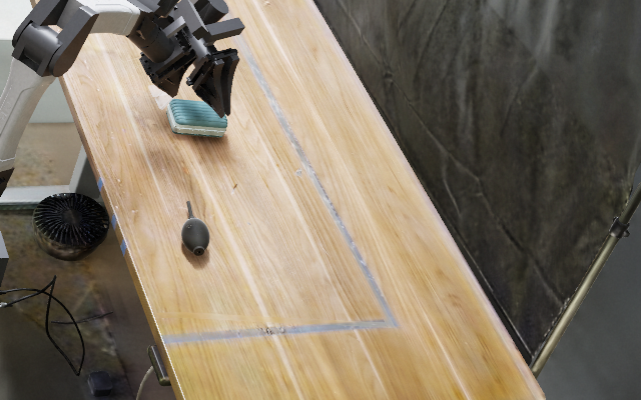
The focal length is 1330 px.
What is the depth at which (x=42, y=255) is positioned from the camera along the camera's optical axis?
141.74 inches

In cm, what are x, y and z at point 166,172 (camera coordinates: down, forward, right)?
(-5.5, 266.3, -30.7)

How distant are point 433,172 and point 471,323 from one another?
0.421 m

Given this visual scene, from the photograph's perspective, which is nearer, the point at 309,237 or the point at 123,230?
the point at 123,230

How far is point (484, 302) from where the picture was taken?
271.7 cm

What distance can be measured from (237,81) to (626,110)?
906 mm

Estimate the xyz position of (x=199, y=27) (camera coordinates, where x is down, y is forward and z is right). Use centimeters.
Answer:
(-32.3, 249.2, -22.5)

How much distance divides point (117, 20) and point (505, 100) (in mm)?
859

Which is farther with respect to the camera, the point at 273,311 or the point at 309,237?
the point at 309,237

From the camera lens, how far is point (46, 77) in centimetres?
220.3

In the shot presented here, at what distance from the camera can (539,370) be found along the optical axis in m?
2.663

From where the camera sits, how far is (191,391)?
2.268 m

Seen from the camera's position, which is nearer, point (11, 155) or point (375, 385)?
point (11, 155)

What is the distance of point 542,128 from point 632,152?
24.6 cm

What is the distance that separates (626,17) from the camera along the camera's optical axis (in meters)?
2.465

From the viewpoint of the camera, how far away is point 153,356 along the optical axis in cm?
233.2

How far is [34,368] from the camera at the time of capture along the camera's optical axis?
3.310 m
